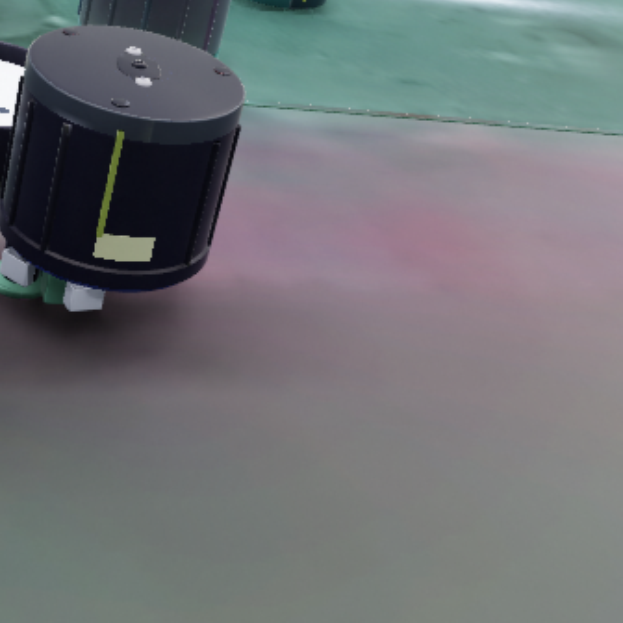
Range to the point at x=143, y=484? Answer in cm. Round it. Return JSON. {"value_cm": 32}
Estimate how far from the lens the point at x=288, y=601 is. Answer in cm. Round it. Return JSON. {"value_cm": 30}
Which of the point at x=401, y=32 or the point at x=462, y=249 is the shorter distance from the camera? Return JSON. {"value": "point at x=462, y=249"}
is the point at x=590, y=152 more distant from the lens than the point at x=431, y=392
Return JSON. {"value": true}
camera to the point at x=356, y=19 distance pls
Answer in cm. Round it. Return JSON. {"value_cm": 62}
Estimate the distance that separates the point at x=288, y=601 and the point at x=143, y=484. Answer in cm. Round it. Return JSON. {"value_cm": 4}
The point at x=431, y=392 to the point at x=356, y=19, how far? Answer in cm. Round it. Return JSON. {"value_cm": 28}
